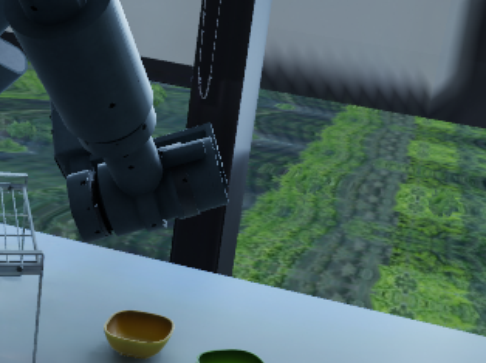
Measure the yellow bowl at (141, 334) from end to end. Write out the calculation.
Physical size ≈ 9.6 cm
Edges: (103, 327), (168, 340)
Size in pixels = √((168 − 103)² + (340 − 327)²) = 66 px
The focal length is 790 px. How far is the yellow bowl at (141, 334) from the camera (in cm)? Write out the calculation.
Depth = focal length × physical size / size in pixels = 790 × 9.6 / 66 = 114.9 cm
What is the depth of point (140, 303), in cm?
126.8
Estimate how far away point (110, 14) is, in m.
0.52
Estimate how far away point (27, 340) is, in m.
1.10
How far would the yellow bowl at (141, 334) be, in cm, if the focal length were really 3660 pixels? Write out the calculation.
Depth = focal length × physical size / size in pixels = 3660 × 9.6 / 66 = 532.4 cm
